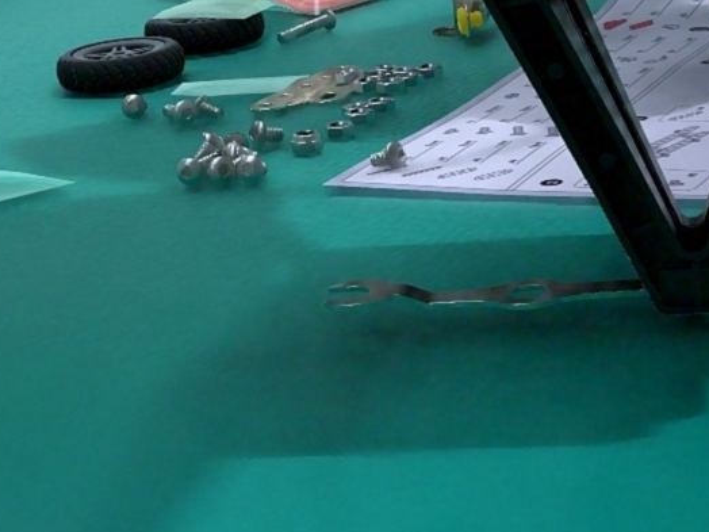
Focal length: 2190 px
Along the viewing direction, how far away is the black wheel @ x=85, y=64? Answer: 60.1cm
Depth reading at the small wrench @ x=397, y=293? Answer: 38.3cm
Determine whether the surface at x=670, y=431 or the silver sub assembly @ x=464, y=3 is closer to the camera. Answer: The surface at x=670, y=431
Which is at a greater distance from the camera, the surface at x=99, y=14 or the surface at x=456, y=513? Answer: The surface at x=99, y=14
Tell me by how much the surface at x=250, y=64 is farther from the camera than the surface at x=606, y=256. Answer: 20.8cm
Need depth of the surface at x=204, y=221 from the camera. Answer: 47.0cm
